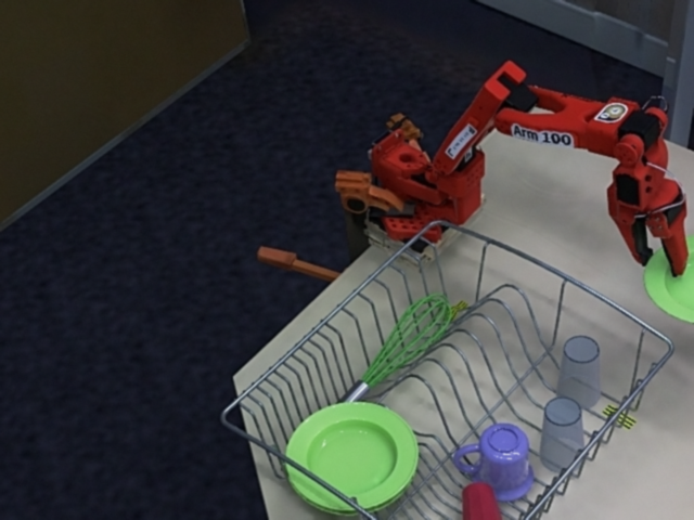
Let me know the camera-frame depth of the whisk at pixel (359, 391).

Approximately 1.39 m.

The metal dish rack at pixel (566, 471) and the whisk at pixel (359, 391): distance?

My estimate is 0.25 m.

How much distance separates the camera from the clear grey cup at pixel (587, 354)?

About 1.35 m.

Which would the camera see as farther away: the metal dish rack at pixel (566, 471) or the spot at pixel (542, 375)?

The spot at pixel (542, 375), I'd say.

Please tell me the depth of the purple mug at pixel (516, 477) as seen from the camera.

Its depth is about 1.30 m.

